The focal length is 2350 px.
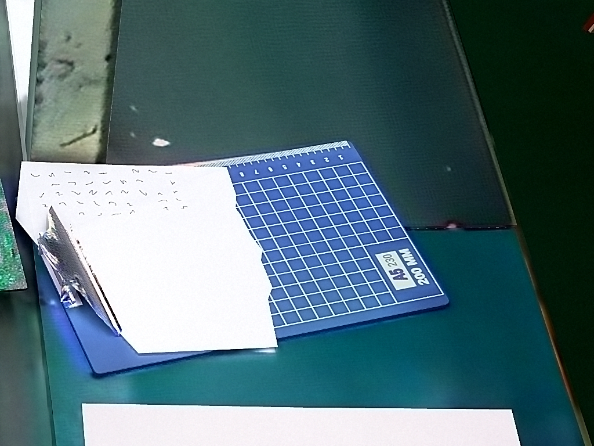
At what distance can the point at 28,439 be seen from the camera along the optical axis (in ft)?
4.394

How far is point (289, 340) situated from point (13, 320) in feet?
0.544

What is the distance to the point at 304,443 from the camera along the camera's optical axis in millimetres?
1349

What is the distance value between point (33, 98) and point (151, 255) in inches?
4.80

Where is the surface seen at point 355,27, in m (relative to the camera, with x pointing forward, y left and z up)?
(1.656, -0.041, 0.137)

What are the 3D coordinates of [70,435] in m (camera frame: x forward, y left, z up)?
(1.334, 0.128, -0.121)

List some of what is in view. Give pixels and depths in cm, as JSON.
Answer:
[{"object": "white paper", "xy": [159, 284], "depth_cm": 142.8}, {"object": "blue clipboard", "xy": [336, 234], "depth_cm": 148.5}]

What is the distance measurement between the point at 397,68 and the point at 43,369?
0.380m

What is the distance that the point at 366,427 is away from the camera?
136.5 centimetres

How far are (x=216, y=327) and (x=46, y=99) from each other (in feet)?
0.591

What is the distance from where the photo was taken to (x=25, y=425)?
134.7 centimetres

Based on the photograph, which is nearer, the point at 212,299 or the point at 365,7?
the point at 212,299

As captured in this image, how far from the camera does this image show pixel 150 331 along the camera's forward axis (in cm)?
139.7

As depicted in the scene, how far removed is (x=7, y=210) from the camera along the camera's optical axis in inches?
56.54

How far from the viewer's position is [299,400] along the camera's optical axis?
1.378 m

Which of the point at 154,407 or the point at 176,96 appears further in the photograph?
the point at 176,96

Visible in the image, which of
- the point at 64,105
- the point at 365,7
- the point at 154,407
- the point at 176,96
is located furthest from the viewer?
the point at 365,7

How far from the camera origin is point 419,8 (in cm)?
168.3
